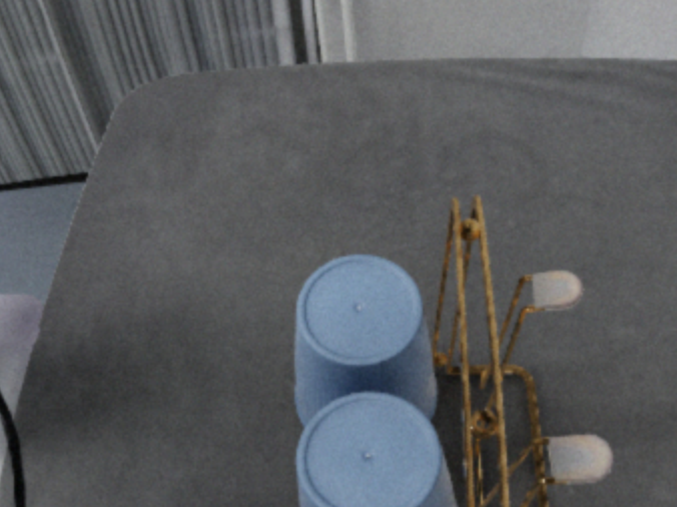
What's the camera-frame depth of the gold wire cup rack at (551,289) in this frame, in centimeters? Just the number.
29.0
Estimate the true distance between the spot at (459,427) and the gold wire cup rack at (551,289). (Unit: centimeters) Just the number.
14.9
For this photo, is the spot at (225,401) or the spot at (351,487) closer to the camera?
spot at (351,487)
